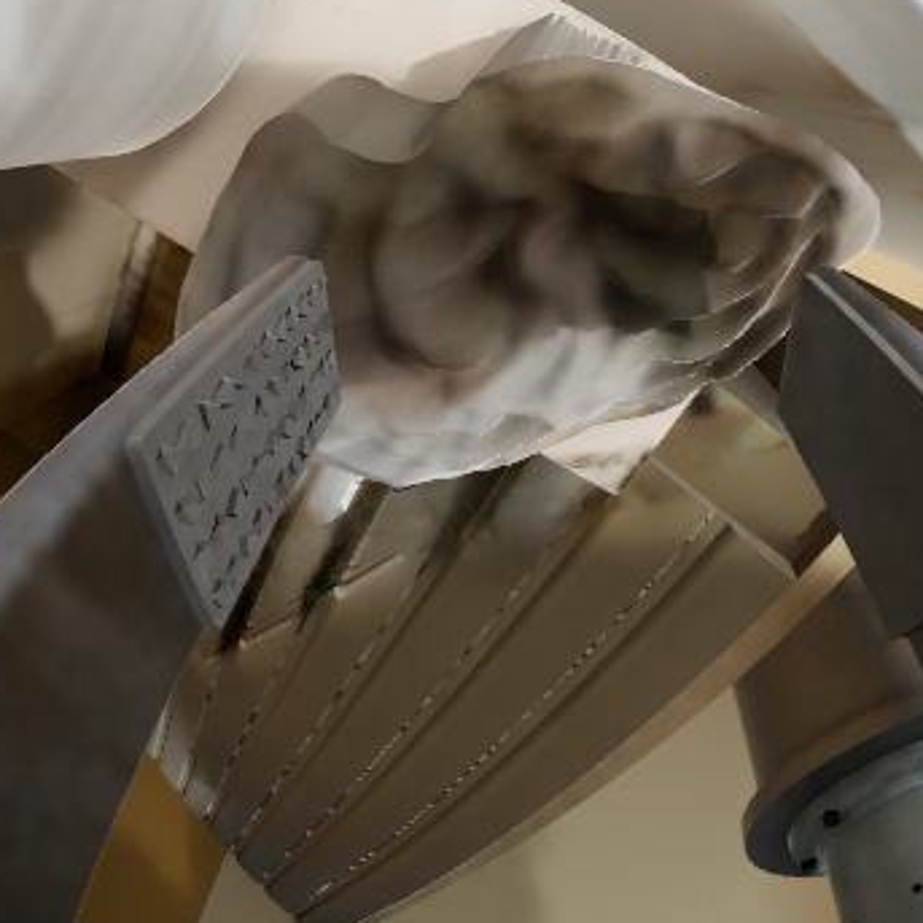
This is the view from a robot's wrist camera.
- point (348, 612) offset left or right of the jaws: 9 centimeters to the left
- point (760, 851) offset left or right of the jaws: 13 centimeters to the right
- point (294, 146) offset left or right of the jaws: 5 centimeters to the left
- point (294, 146) depth from viewpoint: 10 centimeters
- point (348, 612) ahead of fingertips along the tool axis: 9 centimeters
- required vertical gripper shift to point (348, 612), wrist frame: 17 centimeters down
- wrist-cam vertical offset from the tool axis to point (294, 146): 3 centimeters up
